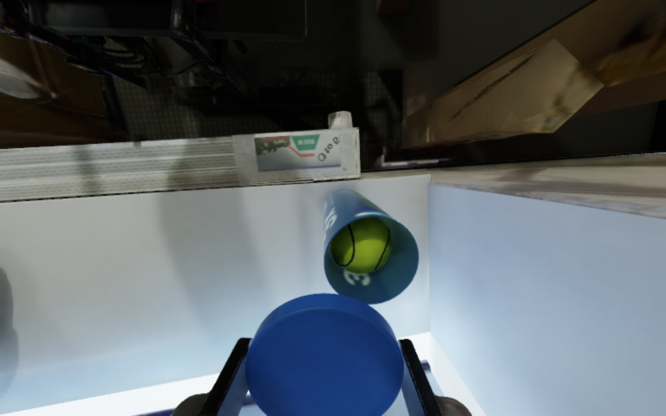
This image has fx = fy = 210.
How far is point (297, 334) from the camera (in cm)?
9.6
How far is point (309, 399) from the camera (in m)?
0.104
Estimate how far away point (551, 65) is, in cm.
36.8
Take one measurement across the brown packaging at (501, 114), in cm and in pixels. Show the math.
Real size: about 16.3 cm
Opposite edges: (481, 76), (512, 135)
Apparent size = sqrt((512 - 481)^2 + (135 - 76)^2) = 67 px
